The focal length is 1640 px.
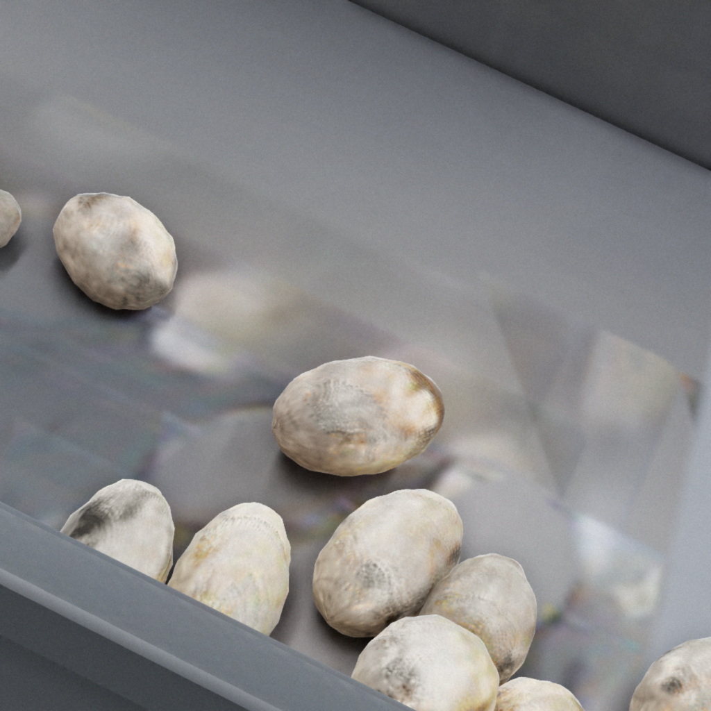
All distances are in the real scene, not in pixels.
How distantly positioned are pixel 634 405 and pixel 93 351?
0.201 m

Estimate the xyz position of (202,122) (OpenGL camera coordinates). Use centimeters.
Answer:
(-6.0, 9.1, -64.3)

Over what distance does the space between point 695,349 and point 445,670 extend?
20.0 cm

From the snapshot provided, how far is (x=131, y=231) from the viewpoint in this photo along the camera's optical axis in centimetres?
57.1

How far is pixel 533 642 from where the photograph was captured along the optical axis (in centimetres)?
55.3

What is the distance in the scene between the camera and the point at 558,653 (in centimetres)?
55.3

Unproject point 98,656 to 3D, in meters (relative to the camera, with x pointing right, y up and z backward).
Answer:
(-0.048, -0.056, -0.307)

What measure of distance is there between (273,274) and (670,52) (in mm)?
181

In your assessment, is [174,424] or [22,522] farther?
[174,424]

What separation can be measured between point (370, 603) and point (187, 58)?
0.252 meters

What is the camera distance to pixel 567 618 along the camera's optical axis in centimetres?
56.0

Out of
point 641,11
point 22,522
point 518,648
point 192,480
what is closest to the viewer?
point 22,522

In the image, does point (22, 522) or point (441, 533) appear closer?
point (22, 522)

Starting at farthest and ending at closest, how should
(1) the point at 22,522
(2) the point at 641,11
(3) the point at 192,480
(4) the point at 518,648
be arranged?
(2) the point at 641,11 > (3) the point at 192,480 > (4) the point at 518,648 > (1) the point at 22,522

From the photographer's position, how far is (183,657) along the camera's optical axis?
0.976 feet

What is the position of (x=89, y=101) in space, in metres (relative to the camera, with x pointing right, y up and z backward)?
(-0.103, 0.099, -0.638)

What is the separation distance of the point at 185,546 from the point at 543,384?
5.93 inches

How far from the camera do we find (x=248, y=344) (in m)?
0.593

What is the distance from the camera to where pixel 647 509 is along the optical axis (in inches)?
23.18

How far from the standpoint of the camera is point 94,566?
11.94 inches

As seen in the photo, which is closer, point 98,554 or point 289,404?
point 98,554

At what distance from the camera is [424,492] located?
0.550m

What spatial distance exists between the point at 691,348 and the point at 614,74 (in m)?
0.118
